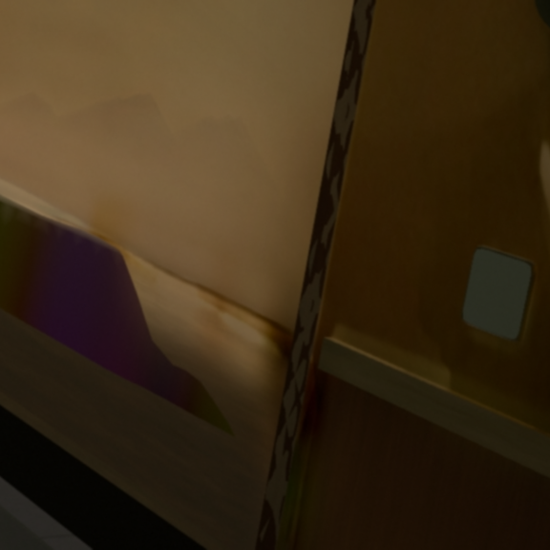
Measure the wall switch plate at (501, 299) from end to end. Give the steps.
True span ≈ 8.5 cm
Edge pixels: (490, 333), (507, 253)
Span in the image = √((507 − 490)² + (333 − 253)²) = 82 px
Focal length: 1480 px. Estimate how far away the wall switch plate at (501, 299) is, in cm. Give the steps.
Distance from the camera = focal length × true span ÷ span in the image = 1480 × 8.5 ÷ 82 = 153.4 cm
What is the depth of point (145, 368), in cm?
208.6
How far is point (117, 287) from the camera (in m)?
2.15
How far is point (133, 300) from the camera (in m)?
2.12
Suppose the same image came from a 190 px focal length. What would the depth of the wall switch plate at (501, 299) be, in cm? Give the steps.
Distance from the camera = focal length × true span ÷ span in the image = 190 × 8.5 ÷ 82 = 19.7 cm
